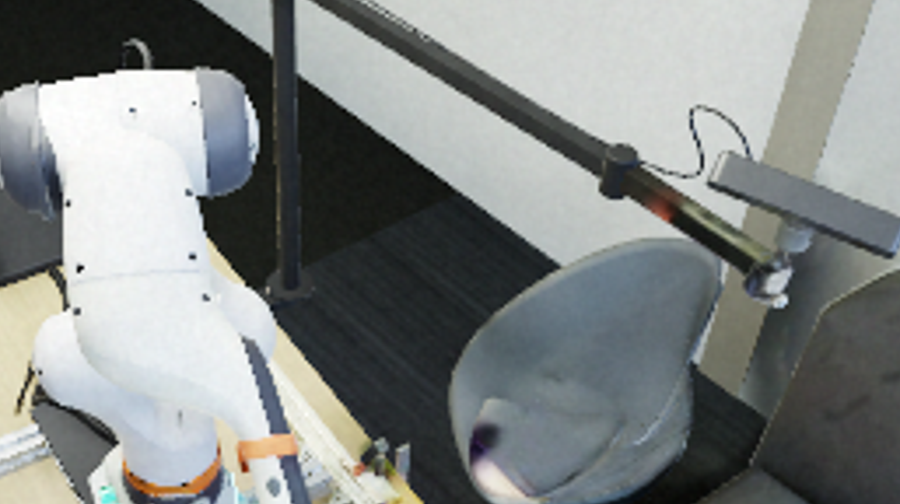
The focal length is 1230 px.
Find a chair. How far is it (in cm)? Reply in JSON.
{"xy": [604, 414], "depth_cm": 227.3}
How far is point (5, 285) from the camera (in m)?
1.924
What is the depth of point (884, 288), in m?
2.116
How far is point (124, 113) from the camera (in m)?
0.968
